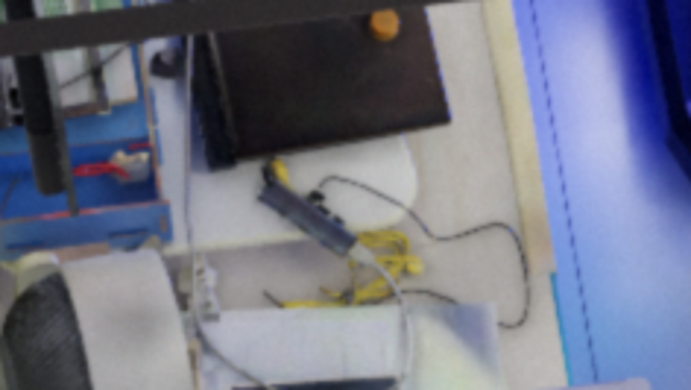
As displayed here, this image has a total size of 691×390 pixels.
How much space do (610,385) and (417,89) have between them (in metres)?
0.596

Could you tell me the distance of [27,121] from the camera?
13.080 ft

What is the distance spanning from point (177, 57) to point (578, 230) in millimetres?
962

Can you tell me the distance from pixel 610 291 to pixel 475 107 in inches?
30.72

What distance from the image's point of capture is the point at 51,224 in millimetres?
4279

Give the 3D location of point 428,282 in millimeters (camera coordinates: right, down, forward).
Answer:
(90, 95, 4440)

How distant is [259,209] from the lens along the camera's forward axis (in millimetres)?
4393

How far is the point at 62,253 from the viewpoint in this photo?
428.3 centimetres

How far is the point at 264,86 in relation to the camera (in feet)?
14.464

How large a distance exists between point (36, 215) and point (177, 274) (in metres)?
0.189

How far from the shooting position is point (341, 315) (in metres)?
4.337

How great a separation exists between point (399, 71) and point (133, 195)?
0.323 m

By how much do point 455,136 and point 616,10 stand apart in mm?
918

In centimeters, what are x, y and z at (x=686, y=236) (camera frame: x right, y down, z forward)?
(43.6, 5.2, 526.4)

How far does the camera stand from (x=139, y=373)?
13.438 feet

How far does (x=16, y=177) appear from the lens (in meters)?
4.345

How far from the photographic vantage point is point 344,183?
14.454 ft

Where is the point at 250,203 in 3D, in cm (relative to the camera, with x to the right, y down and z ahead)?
(-10.1, 0.9, 439.5)
